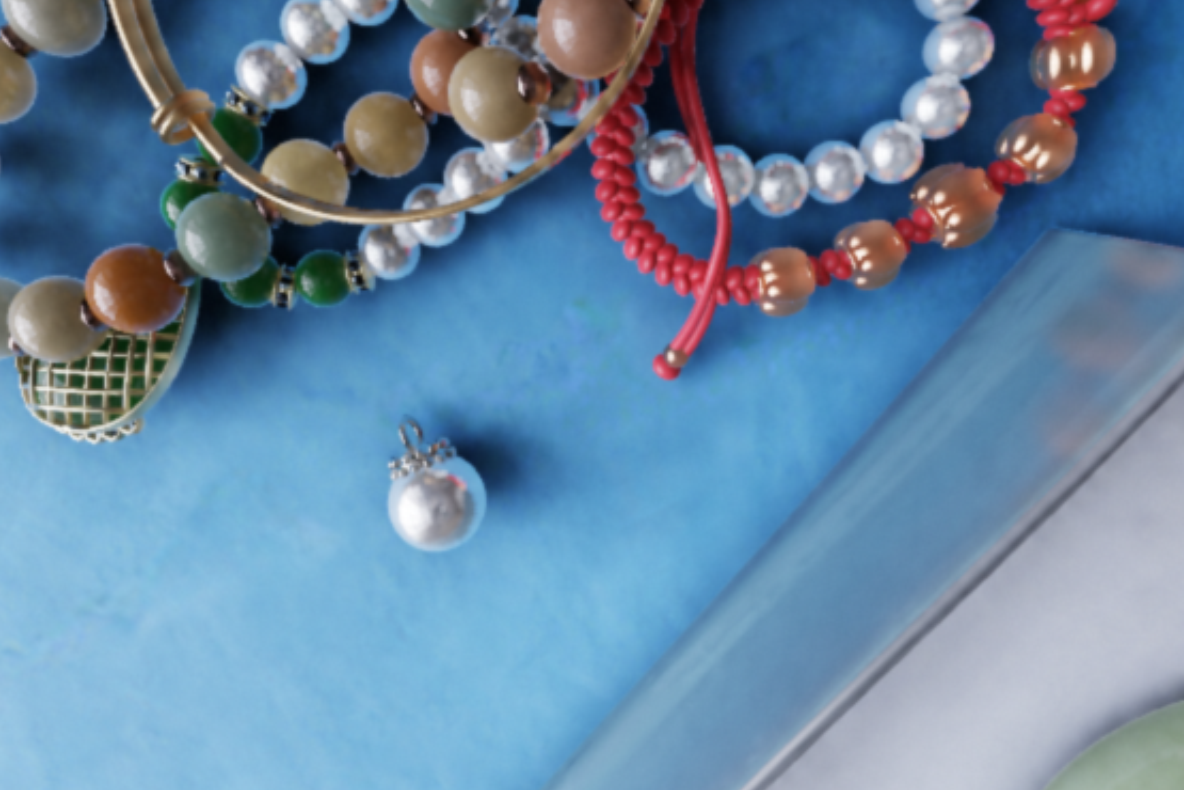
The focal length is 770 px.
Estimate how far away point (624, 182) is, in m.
0.095
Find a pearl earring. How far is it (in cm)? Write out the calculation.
Position in the image: (442, 507)
Edges: (437, 440), (437, 550)
Size in pixels = 550 − 440 = 110 px
Physical size ≈ 1.5 cm
Distance from the camera = focal length × physical size ÷ size in pixels = 770 × 1.5 ÷ 110 = 10.5 cm
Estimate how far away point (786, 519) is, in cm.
11.9
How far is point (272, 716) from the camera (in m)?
0.124
